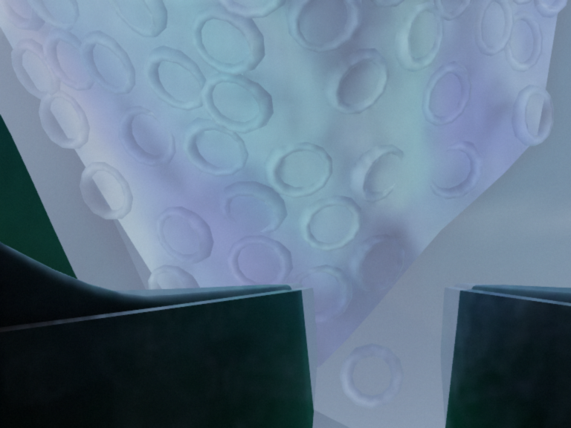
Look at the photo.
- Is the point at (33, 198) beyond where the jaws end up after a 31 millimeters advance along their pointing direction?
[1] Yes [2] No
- 2
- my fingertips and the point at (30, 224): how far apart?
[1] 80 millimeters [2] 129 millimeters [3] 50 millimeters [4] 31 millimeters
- 3
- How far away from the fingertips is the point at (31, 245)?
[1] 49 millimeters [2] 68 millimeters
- 1
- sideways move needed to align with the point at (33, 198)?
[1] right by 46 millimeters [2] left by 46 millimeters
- 2
